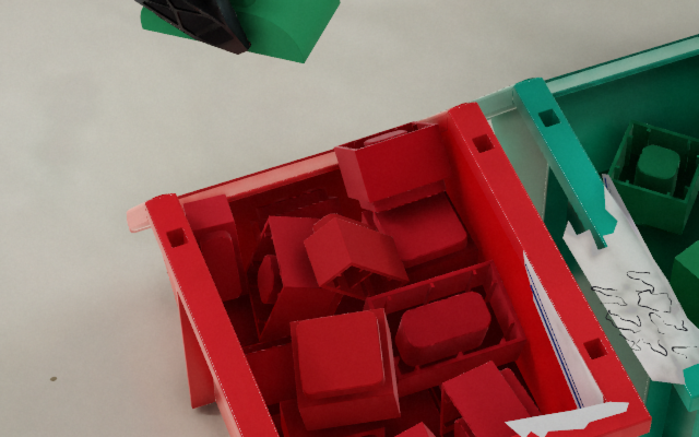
sensor-to-small red block at (350,255) distance: 708 mm
camera depth of the spot at (267,435): 651 mm
the spot at (347,365) distance to camera: 683 mm
depth of the spot at (547,317): 687 mm
d(the spot at (347,365), the small red block at (350,255)): 42 mm
the spot at (297,247) depth from viewpoint: 727 mm
